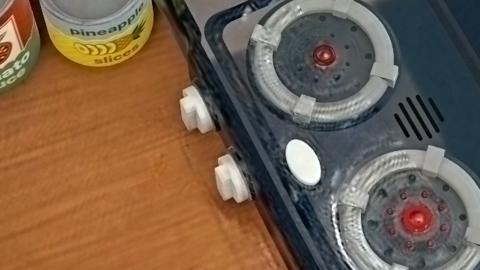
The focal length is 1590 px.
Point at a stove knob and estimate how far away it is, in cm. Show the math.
Pixel: (226, 175)
Edge pixels: (217, 158), (239, 202)
Apparent size = √((239 - 217)² + (202 - 158)²) = 49 px
Physical size ≈ 2.9 cm
Depth = focal length · physical size / apparent size = 1590 · 2.9 / 49 = 94.1 cm
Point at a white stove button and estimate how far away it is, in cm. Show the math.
Pixel: (307, 161)
Edge pixels: (292, 140), (314, 184)
Apparent size = √((314 - 292)² + (184 - 140)²) = 49 px
Physical size ≈ 2.9 cm
Depth = focal length · physical size / apparent size = 1590 · 2.9 / 49 = 94.1 cm
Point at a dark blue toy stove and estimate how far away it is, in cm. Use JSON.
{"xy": [445, 145], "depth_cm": 90.8}
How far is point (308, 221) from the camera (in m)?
0.883
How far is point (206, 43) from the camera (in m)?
0.929
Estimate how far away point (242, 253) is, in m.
0.919
